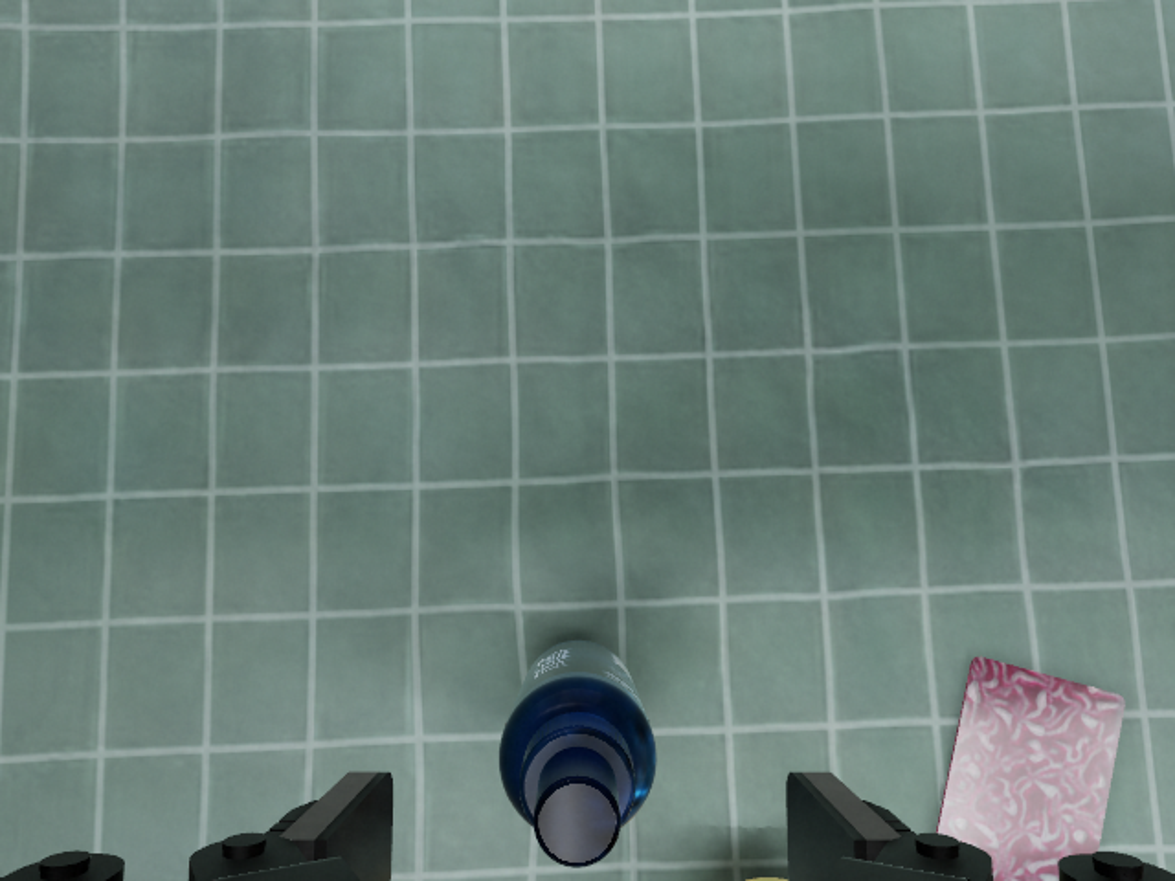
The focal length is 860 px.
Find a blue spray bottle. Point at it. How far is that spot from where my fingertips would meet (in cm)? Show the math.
Where the fingertips would meet: at (589, 832), depth ≈ 14.6 cm
Blue spray bottle: at (570, 676), depth ≈ 22.3 cm
Forward = object depth − fingertip depth = 22.3 − 14.6 = 7.7 cm
Right of the fingertips ≈ -0.5 cm
Down from the fingertips ≈ -0.5 cm
Total distance = √(forward² + right² + down²) = √(7.7² + (-0.5)² + (-0.5)²) = 7.7 cm
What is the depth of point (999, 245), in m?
0.336
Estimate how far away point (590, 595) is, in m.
0.319
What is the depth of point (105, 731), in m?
0.311
